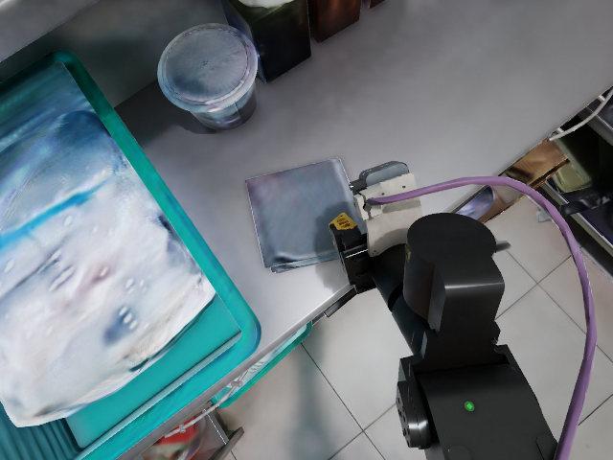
the tub @ column 192, row 74 distance from viewpoint (m): 0.501
closest between the spot at column 386, row 185 and the spot at column 252, row 268: spot at column 386, row 185
measured depth of the spot at column 571, row 247 (m): 0.278
the dark tapered container @ column 287, row 46 vs the spot at column 147, row 451 nearer: dark tapered container @ column 287, row 46
